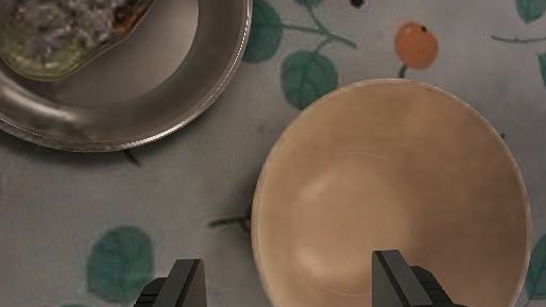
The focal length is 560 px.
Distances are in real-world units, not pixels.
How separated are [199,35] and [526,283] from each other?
0.21 meters

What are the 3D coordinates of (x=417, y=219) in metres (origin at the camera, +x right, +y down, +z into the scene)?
(0.072, 0.033, 0.274)

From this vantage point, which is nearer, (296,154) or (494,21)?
(296,154)

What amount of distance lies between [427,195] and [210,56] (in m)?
0.12

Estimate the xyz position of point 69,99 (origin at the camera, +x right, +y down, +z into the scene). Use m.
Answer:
(-0.092, -0.024, 0.256)

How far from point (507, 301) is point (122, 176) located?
0.576 feet

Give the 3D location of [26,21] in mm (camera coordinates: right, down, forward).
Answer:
(-106, -57, 244)

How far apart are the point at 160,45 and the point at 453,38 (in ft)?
0.51

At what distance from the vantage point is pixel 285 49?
0.920 ft

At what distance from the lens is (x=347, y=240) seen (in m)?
0.27

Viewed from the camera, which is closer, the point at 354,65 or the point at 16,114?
the point at 16,114

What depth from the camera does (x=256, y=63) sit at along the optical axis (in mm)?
277

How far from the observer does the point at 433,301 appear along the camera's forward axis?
12.8cm

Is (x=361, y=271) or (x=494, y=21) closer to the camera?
(x=361, y=271)

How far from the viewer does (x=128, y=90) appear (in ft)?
0.86

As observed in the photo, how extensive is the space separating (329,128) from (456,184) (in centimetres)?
6.7

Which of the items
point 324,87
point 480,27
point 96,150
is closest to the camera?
point 96,150

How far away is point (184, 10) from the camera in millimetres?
271

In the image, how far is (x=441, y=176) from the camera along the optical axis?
26.8cm

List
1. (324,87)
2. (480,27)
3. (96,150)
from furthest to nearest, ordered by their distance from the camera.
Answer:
(480,27)
(324,87)
(96,150)

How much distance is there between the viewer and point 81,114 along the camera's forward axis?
0.25m

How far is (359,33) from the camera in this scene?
289mm

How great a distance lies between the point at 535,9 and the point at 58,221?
0.903ft
